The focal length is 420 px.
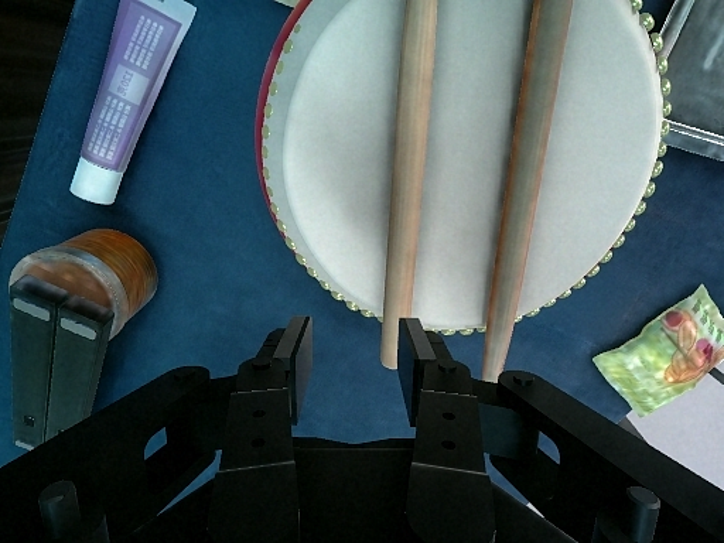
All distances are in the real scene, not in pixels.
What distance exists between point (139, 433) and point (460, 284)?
185 millimetres

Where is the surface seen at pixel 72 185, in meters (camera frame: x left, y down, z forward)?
(0.217, -0.064, 0.318)

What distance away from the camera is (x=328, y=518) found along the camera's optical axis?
0.067 m

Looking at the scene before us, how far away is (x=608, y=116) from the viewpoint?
0.672 ft

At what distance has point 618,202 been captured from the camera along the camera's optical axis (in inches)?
8.68

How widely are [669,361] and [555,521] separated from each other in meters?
0.356

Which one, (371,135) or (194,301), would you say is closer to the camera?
(371,135)

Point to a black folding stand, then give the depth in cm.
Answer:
(40, 366), 32.7 cm

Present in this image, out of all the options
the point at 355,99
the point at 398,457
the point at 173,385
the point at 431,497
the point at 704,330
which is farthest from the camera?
the point at 704,330

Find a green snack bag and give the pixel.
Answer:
(669, 369)

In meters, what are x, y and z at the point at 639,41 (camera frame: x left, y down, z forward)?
(-0.127, -0.105, 0.194)

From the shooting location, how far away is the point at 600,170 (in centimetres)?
21.4

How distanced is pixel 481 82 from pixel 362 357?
0.896 feet

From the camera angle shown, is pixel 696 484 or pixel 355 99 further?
pixel 355 99

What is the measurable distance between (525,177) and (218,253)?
265mm

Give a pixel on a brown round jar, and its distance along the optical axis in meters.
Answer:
(139, 262), 0.352 meters

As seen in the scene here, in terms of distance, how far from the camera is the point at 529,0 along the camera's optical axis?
188 mm

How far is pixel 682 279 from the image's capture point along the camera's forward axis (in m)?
0.369

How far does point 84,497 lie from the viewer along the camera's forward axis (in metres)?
0.077

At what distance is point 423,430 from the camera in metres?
0.079

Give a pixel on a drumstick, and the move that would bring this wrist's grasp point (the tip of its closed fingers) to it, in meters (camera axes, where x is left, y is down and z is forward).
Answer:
(533, 96), offset (-0.079, -0.106, 0.036)
